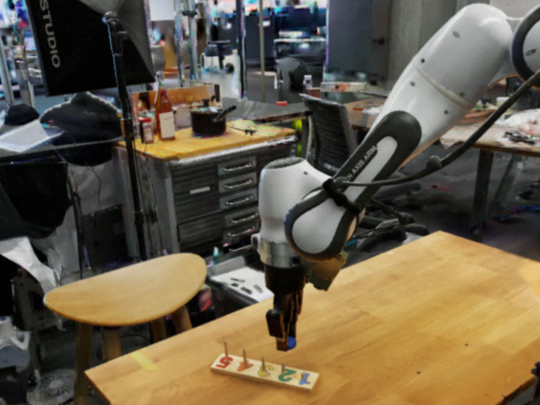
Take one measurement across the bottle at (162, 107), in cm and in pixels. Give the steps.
True size ≈ 28.0 cm
Edges: (159, 71), (166, 139)
Size in the image = sqrt((166 - 159)^2 + (139 - 71)^2) = 68 px
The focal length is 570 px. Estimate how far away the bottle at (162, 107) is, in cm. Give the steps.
Distance from the camera = focal length * true size / size in the image = 570 * 28.0 / 68 = 234.7 cm
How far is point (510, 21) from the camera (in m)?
0.733
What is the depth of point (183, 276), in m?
1.474
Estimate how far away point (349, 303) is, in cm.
141.4
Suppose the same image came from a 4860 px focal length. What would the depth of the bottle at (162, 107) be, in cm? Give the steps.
Distance from the camera = focal length * true size / size in the image = 4860 * 28.0 / 68 = 2001.2 cm
